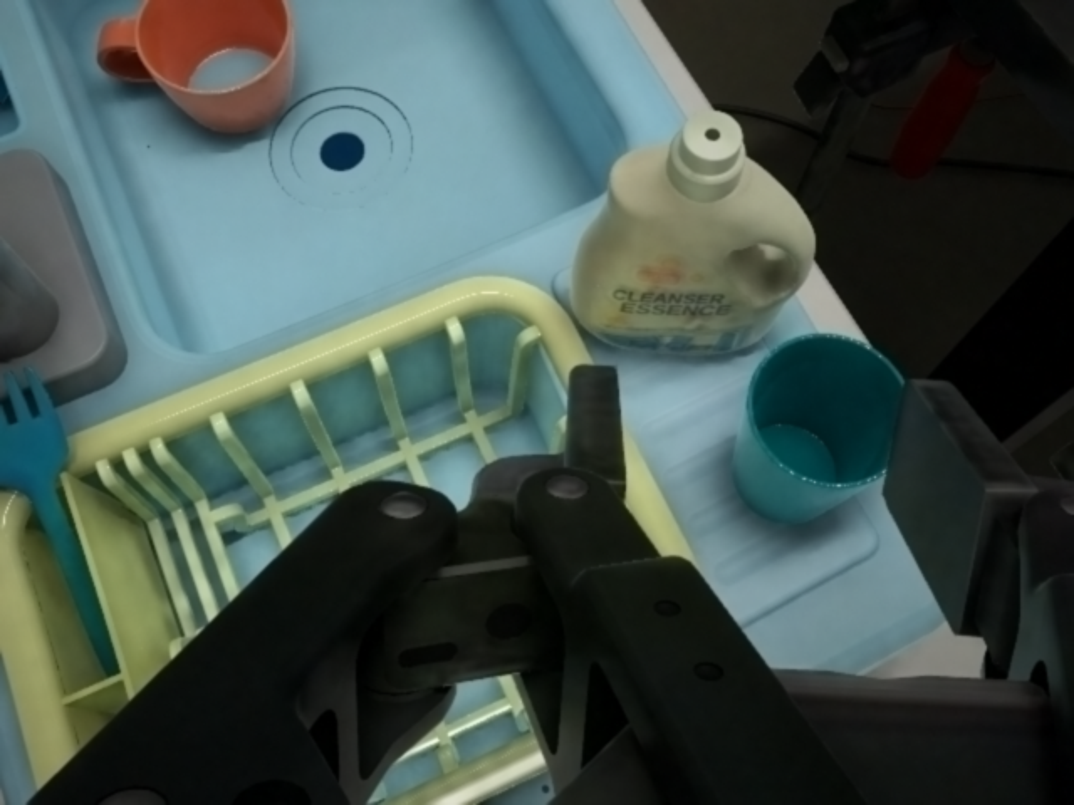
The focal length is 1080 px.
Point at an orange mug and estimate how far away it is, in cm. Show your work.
Location: (220, 27)
Endpoints: (99, 66), (293, 66)
Size in the image = 293 - 99 = 194 px
Real size ≈ 7.6 cm
Distance = focal length · real size / size in the image = 1080 · 7.6 / 194 = 42.3 cm
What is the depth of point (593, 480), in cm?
12.4
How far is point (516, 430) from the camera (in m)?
0.384
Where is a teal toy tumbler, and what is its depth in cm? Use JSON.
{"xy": [814, 443], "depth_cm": 31.6}
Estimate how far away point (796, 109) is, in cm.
127.1
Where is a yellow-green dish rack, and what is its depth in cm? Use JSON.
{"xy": [42, 675], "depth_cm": 28.9}
